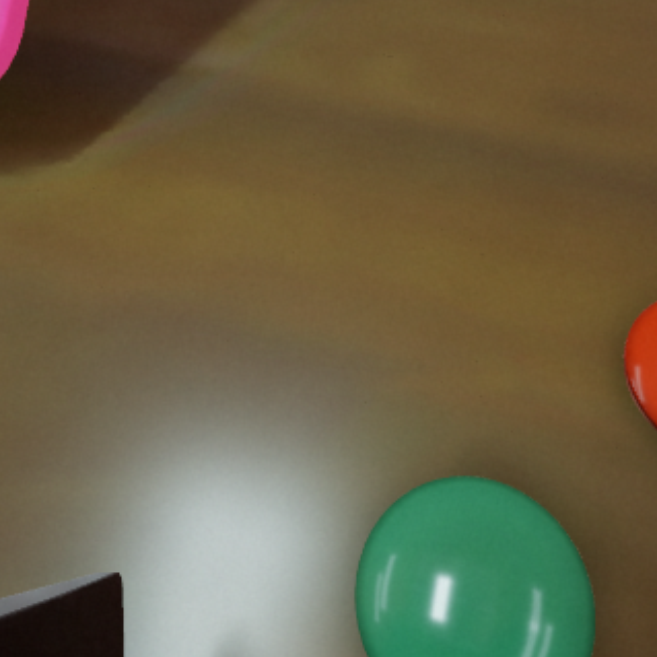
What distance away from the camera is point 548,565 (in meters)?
0.116

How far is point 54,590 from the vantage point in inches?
2.91

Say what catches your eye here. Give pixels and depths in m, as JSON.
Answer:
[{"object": "green round magnet", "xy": [482, 655], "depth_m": 0.109}]

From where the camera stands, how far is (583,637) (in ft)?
0.370

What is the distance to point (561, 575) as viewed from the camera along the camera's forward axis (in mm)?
115

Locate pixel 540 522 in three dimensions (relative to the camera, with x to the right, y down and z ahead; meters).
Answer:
(0.037, 0.032, 0.121)

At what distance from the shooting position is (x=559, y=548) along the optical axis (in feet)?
0.388

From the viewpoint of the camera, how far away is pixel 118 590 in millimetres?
87

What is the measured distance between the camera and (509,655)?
0.357ft

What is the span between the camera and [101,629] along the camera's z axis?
0.082 meters
